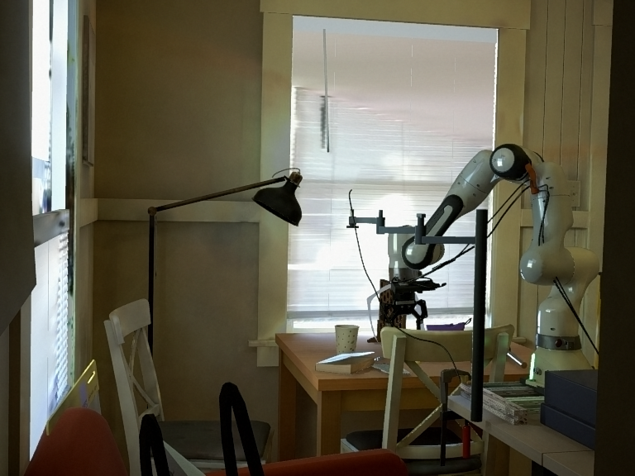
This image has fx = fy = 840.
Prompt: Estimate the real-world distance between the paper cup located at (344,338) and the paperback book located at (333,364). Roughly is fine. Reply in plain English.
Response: It comes to 0.2 m.

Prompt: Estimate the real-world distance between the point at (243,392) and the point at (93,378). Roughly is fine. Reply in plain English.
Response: It comes to 1.5 m.

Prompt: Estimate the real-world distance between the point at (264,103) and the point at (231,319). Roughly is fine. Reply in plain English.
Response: It comes to 0.9 m.

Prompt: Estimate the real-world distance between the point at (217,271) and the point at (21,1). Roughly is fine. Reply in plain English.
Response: It comes to 2.2 m.

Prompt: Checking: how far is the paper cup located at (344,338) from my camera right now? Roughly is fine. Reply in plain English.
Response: That's 2.9 m.

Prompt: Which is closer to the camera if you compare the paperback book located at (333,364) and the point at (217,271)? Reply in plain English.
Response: It looks like the paperback book located at (333,364) is nearer.

